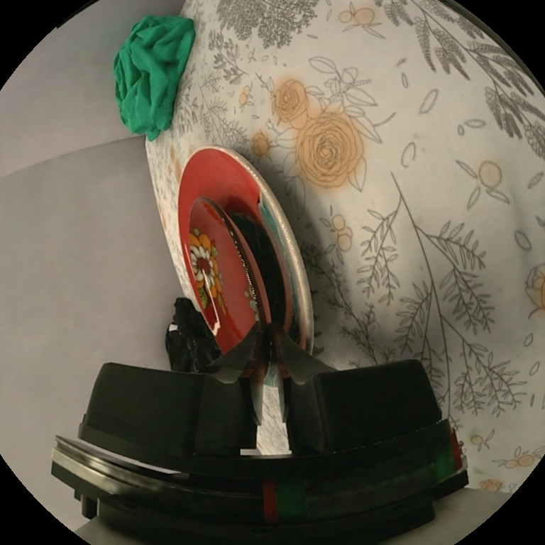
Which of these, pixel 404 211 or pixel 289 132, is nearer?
pixel 404 211

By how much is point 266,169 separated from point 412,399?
14.6 cm

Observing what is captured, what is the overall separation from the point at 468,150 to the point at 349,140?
0.054 meters

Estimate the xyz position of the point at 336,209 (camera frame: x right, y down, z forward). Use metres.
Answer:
(0.032, -0.032, 0.108)

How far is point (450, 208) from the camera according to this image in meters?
0.064

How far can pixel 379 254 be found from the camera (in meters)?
0.096

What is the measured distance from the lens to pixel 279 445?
330mm

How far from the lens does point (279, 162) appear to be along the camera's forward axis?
0.129 m

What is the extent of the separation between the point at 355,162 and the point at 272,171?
62 mm

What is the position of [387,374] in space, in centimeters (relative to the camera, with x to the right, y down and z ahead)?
(1.8, 1.6, 2.9)

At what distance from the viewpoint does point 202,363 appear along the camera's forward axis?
34.3 centimetres

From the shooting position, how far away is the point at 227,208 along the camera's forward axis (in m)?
0.177

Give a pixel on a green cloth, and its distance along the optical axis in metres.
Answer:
[139,76], 0.191 metres

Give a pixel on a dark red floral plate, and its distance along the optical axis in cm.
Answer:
(218, 240), 18.6 cm

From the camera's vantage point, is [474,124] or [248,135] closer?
[474,124]

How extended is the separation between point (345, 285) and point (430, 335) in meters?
0.053

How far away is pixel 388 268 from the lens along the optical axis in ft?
0.310

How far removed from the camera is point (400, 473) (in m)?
0.018

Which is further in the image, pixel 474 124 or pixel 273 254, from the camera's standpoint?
pixel 273 254
